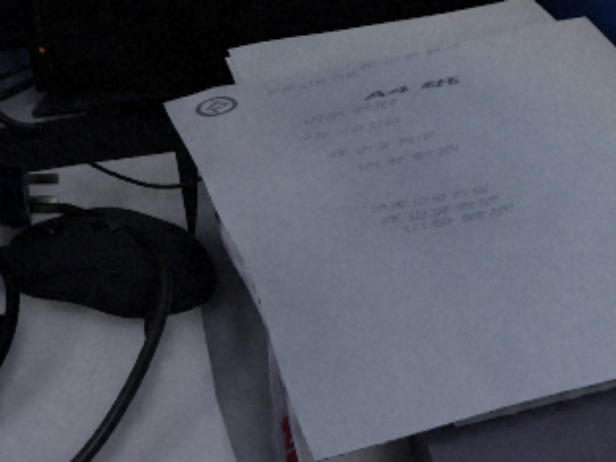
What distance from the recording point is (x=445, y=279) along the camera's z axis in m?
0.377

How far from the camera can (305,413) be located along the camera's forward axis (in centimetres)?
32.4

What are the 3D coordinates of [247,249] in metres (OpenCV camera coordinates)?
(-0.025, 0.008, 0.386)

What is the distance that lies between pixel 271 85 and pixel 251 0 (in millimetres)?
143

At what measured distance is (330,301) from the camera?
36.4cm

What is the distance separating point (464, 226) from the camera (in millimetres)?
405

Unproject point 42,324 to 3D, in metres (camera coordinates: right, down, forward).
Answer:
(-0.145, 0.052, 0.511)

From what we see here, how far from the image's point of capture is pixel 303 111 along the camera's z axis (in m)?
0.479

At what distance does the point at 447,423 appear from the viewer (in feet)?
1.045

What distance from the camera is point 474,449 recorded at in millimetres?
326

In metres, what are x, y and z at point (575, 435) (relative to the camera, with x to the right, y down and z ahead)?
(0.103, 0.078, 0.331)

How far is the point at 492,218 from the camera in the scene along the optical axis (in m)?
0.410

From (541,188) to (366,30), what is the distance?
0.184 meters

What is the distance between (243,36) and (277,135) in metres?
0.198

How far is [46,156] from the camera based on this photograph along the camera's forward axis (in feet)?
2.106

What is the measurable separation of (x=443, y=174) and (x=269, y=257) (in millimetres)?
107
